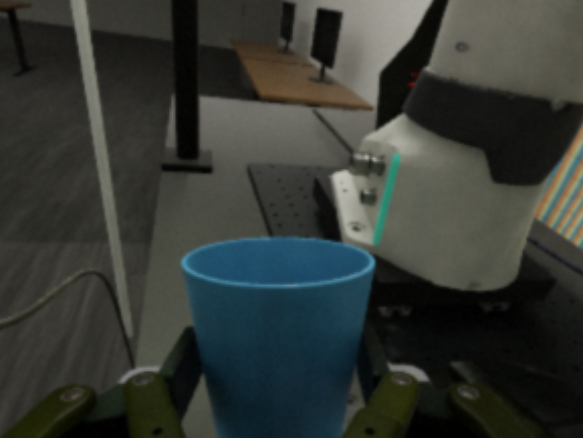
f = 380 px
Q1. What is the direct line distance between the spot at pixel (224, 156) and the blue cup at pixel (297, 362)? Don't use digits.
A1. fifty-three centimetres

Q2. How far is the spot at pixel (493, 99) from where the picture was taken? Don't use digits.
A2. twenty-four centimetres

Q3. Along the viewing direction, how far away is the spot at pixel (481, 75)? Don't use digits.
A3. twenty-four centimetres

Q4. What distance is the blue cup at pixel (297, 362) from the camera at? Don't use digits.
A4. twelve centimetres

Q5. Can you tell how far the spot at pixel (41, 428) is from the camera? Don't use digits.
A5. nine centimetres

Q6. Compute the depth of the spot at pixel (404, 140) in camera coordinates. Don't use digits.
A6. thirty centimetres

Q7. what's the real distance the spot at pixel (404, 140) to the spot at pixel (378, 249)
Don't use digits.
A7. nine centimetres

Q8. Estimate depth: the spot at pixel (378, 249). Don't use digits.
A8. thirty-one centimetres

